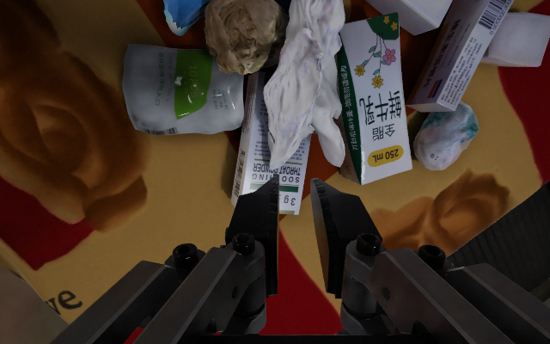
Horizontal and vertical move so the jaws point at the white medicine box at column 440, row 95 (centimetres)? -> right: 11.6 / up: 2.8
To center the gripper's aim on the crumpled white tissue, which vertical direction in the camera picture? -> up
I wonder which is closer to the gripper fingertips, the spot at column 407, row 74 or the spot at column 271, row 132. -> spot at column 271, row 132
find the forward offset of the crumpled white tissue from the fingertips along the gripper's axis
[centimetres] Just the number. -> 6.5
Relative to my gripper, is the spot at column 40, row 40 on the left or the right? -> left
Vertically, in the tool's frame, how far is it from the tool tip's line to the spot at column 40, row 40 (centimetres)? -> up: 6.6
